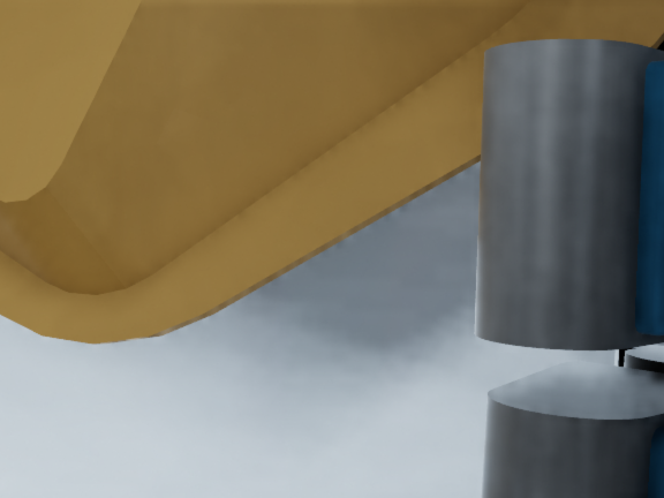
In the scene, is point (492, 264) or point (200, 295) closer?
point (492, 264)

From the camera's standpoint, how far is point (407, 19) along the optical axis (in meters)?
0.11

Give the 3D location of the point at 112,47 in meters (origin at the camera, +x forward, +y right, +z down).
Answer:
(0.107, -0.025, -0.023)

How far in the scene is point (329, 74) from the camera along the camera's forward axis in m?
0.11

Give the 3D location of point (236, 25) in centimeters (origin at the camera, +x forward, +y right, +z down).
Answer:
(11.0, -1.1, -2.7)

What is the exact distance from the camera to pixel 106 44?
10.7cm

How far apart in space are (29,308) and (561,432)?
79mm

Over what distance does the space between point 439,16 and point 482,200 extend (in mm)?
45

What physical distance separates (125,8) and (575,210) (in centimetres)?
6.1

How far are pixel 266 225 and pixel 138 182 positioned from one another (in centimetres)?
1.7

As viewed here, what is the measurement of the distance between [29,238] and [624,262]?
7.5 centimetres

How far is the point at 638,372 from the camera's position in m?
0.09

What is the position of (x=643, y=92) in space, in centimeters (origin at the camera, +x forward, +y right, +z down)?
(7.2, 2.5, -1.2)

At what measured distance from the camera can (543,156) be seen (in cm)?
7.1

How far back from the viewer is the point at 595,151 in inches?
2.75

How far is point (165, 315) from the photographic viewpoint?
11.6cm

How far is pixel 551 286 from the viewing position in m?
0.07

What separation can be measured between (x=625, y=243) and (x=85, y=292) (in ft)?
0.24

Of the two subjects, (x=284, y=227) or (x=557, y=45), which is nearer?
(x=557, y=45)

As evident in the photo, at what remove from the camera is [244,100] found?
0.371 ft
